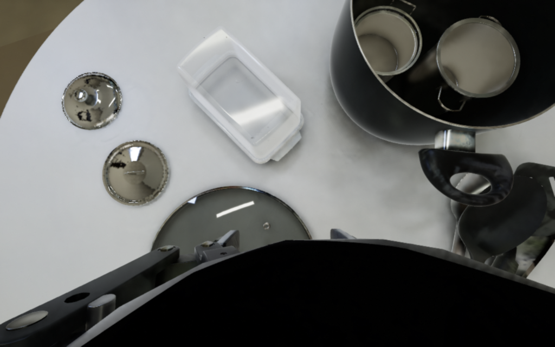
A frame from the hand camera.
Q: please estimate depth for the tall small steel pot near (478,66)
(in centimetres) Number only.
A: 24.3
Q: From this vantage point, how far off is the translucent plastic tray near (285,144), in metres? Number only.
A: 0.250
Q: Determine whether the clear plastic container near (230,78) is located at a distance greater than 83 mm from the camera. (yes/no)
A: yes
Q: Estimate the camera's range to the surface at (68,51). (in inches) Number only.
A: 11.0
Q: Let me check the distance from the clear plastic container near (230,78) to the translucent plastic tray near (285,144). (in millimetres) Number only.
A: 106
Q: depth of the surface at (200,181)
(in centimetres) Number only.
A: 26.6
